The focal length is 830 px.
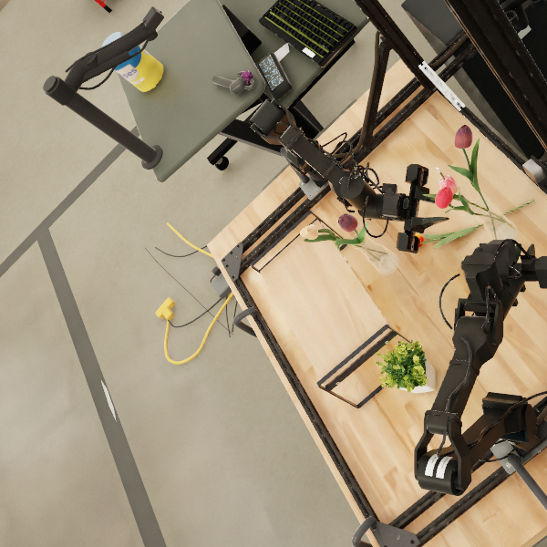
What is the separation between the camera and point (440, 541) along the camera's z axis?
64.46 inches

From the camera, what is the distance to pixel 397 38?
6.432ft

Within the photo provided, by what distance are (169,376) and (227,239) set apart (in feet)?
4.09

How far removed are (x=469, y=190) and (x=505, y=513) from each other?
745 mm

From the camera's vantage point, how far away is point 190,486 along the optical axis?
3146 mm

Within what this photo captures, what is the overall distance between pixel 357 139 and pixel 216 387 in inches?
55.80

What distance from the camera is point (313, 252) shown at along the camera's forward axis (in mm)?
1947

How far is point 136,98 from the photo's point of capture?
8.696 feet

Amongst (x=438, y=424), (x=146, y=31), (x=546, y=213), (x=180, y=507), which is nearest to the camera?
(x=438, y=424)

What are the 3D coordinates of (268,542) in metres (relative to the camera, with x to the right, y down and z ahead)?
(-0.017, 0.925, 2.839)

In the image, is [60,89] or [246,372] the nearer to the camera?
[60,89]

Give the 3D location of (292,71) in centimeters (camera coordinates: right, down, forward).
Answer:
(5.4, -58.0, 238.7)

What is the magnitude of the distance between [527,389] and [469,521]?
11.23 inches

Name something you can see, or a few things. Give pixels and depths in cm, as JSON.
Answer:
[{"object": "keyboard", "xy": [302, 22], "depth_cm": 240.1}, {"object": "wooden shelf", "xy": [325, 280], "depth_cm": 189.1}, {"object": "purple tulip flower", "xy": [345, 221], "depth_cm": 170.9}, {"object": "green plant", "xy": [415, 366], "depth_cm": 168.7}, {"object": "clear vase", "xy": [492, 221], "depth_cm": 174.4}]

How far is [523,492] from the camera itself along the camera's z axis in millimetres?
1579

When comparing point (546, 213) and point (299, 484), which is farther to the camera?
point (299, 484)

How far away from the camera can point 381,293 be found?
1.97 metres

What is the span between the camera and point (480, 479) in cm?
164.0
